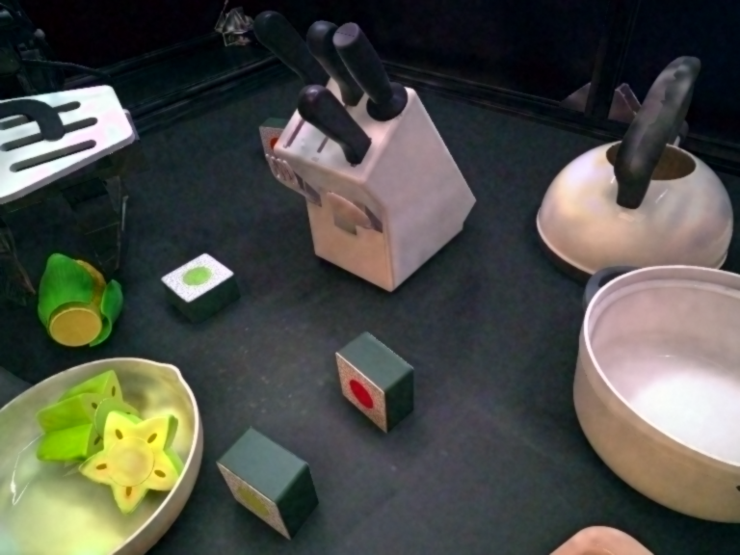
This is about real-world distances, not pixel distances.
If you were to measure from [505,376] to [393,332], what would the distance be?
0.241 ft

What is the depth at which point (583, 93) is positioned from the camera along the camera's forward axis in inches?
19.33

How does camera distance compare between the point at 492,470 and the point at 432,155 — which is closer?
the point at 492,470

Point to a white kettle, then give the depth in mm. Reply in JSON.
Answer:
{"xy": [638, 211], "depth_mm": 312}

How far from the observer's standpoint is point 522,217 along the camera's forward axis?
41.1 centimetres

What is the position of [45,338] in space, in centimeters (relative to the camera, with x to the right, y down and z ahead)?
(-21.7, 4.1, 34.1)

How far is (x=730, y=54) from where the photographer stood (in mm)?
415

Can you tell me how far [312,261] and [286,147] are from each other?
106mm

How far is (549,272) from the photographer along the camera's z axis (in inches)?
14.16

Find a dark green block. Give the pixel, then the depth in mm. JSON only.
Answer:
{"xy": [288, 507], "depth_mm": 218}

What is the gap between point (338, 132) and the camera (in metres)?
0.251

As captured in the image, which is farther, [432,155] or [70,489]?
[432,155]

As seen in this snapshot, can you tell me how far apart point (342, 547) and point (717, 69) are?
1.532 feet

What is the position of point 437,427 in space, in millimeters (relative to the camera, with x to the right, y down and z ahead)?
(36, 80, 272)

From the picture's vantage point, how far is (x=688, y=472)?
20.0 cm

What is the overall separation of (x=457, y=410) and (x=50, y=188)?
0.237m

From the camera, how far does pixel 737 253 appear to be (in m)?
0.362

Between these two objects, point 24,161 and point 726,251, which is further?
point 726,251

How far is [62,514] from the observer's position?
247 millimetres
